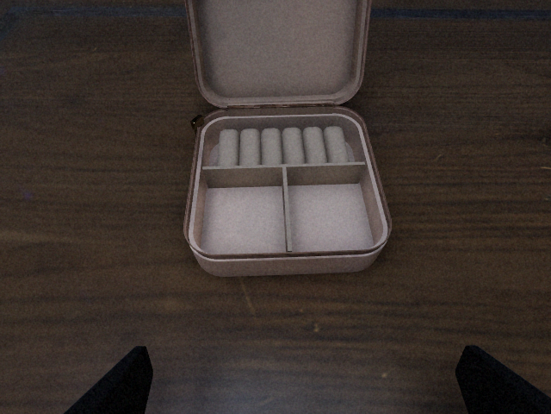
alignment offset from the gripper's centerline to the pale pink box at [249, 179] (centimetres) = left 2.4, then up 1.7
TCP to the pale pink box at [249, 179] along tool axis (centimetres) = 10.1
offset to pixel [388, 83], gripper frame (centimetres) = right 7.9, then up 5.7, then forward 19.6
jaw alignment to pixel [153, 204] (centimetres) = left 8.0, then up 0.3
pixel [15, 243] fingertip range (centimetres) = 16.8
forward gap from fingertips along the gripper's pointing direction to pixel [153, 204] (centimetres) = 9.7
